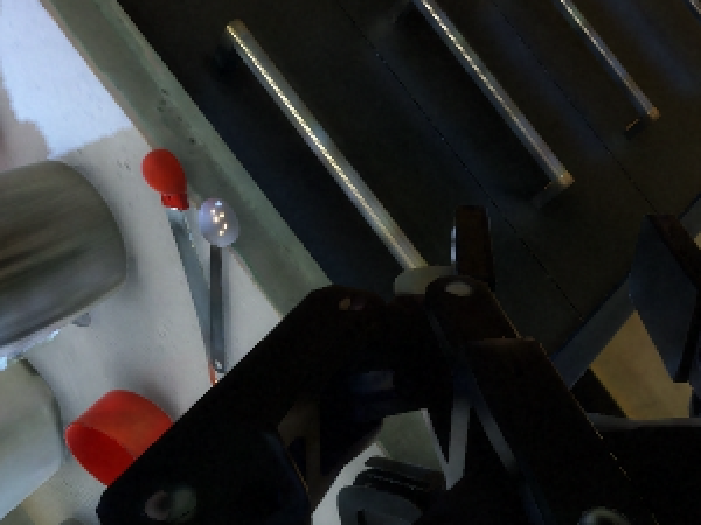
<question>Which way should I jog the tool to line it up with the tall steel cup located at (36, 241), left or right?</question>
<answer>left</answer>
<question>Relative to the gripper's current aim, how far over and up or down is the point at (566, 344)? Answer in cm.</question>
<answer>right: 5.7, down: 17.5</answer>
<question>does the point at (639, 171) fall within 70 cm of gripper tips
True or false?</question>
<answer>true</answer>
<question>Teleop check — nudging the hand 7.2 cm forward, would it still be short of the tall steel cup located at (36, 241)? True or false?</question>
<answer>true</answer>
<question>From where this photo was taken, how far away is the point at (566, 344)? Answer in cm.</question>
<answer>44.0</answer>
